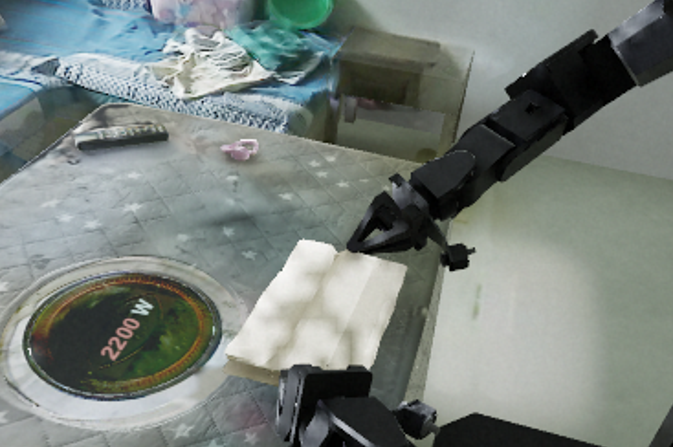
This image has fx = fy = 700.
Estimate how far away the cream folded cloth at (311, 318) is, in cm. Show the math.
Physical size ≈ 14.0 cm
Endpoints: (256, 303), (381, 337)
Size in pixels = √((381 − 256)² + (337 − 303)²) = 130 px
Depth = focal length × physical size / size in pixels = 700 × 14.0 / 130 = 75.4 cm
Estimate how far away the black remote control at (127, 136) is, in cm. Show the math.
Physical size ≈ 15.6 cm
Endpoints: (75, 143), (168, 132)
Size in pixels = √((168 − 75)² + (143 − 132)²) = 94 px
Depth = focal length × physical size / size in pixels = 700 × 15.6 / 94 = 116.2 cm
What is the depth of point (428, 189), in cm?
88.1
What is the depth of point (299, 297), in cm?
78.6
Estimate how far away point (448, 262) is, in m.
0.866
